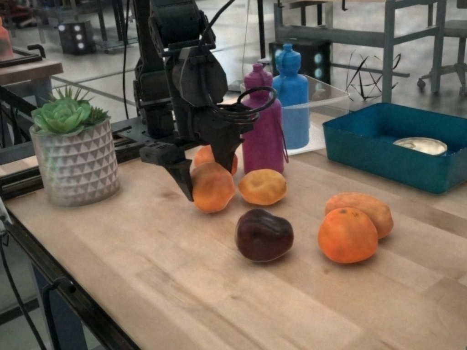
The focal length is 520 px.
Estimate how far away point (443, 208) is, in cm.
75.8
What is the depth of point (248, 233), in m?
0.64
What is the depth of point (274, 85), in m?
0.97
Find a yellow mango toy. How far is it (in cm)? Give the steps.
Location: (274, 183)
Edges: (239, 191), (286, 183)
Size in the image = √((286 - 239)² + (191 - 183)²) = 48 px
Physical size ≈ 7.6 cm
Depth = focal length · physical size / size in the image = 520 · 7.6 / 48 = 82.3 cm
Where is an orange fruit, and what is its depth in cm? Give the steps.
Location: (217, 193)
Edges: (211, 161), (214, 211)
Size in the image = √((214 - 211)² + (211 - 161)²) = 50 px
Physical size ≈ 7.6 cm
Depth = focal length · physical size / size in the image = 520 · 7.6 / 50 = 79.0 cm
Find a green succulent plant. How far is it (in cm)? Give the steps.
Location: (65, 166)
Edges: (64, 96), (88, 205)
Size in the image = √((88 - 64)² + (205 - 96)²) = 112 px
Physical size ≈ 18.6 cm
Depth = focal length · physical size / size in the image = 520 · 18.6 / 112 = 86.4 cm
